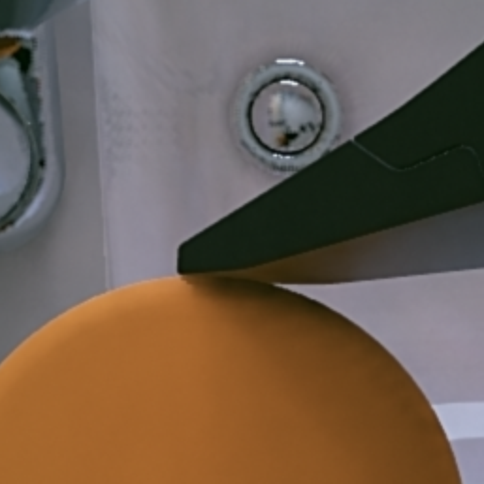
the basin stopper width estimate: 32 millimetres
